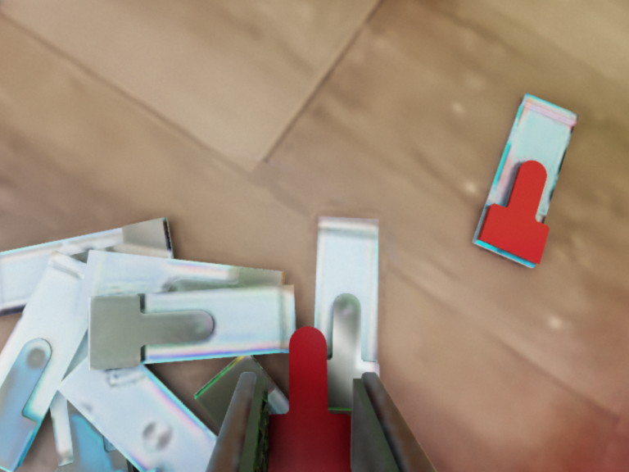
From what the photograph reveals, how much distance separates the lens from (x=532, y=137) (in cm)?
11.4

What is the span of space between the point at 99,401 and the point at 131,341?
22mm

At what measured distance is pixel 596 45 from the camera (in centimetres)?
12.6

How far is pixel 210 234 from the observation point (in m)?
0.095

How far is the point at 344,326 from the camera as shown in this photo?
0.094 meters

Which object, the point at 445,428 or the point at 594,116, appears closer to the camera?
the point at 445,428

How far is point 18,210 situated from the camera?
8.8 cm

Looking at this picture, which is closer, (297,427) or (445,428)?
(297,427)

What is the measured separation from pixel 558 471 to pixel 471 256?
7.6 cm

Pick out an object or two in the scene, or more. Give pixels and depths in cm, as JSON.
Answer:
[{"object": "flat rectangular tag", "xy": [538, 126], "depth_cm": 11.5}]

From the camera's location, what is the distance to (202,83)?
0.102 meters

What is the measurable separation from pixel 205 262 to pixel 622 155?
166 mm

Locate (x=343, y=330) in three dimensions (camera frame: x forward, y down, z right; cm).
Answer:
(9.4, 3.2, 0.9)

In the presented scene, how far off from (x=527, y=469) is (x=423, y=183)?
0.338 ft

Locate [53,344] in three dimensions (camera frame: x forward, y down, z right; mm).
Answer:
(80, 35, -86)

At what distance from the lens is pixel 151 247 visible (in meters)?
0.089

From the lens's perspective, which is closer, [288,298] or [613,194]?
[288,298]

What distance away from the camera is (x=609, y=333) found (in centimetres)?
10.9
